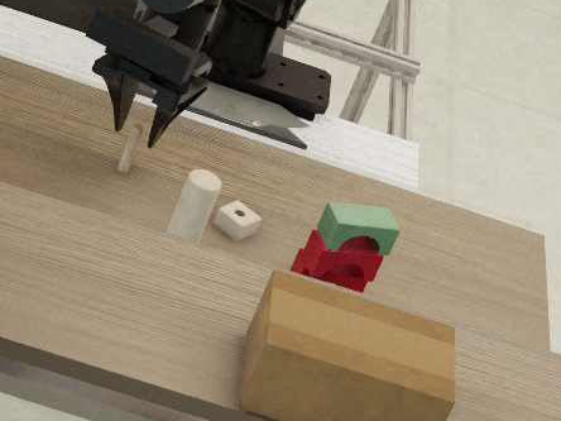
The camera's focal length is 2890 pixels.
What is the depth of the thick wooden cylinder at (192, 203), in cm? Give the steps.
Actual size ≈ 2.8 cm
Edge pixels: (179, 198), (210, 211)
Size in pixels = √((210 − 179)² + (211 − 198)²) = 34 px
Distance from the camera = focal length × actual size ÷ size in pixels = 2890 × 2.8 ÷ 34 = 238.0 cm
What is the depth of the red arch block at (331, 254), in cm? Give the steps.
Actual size ≈ 6.9 cm
Edge pixels: (303, 251), (382, 261)
Size in pixels = √((382 − 303)² + (261 − 251)²) = 80 px
Distance from the camera = focal length × actual size ÷ size in pixels = 2890 × 6.9 ÷ 80 = 249.3 cm
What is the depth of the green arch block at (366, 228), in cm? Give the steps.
Actual size ≈ 7.1 cm
Edge pixels: (317, 224), (399, 232)
Size in pixels = √((399 − 317)² + (232 − 224)²) = 82 px
Distance from the camera = focal length × actual size ÷ size in pixels = 2890 × 7.1 ÷ 82 = 250.2 cm
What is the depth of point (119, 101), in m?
2.524
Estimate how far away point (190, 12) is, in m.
2.460
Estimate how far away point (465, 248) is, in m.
2.691
